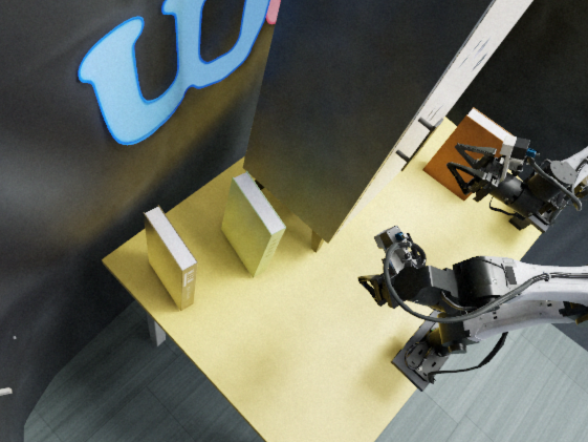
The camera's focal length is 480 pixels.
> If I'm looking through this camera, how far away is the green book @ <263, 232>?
1.103m.
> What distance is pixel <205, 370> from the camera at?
1.158m.
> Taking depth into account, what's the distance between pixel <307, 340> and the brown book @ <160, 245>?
0.470m.
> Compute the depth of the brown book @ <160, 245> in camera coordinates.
1.038m.
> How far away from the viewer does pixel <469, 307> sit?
0.796m.
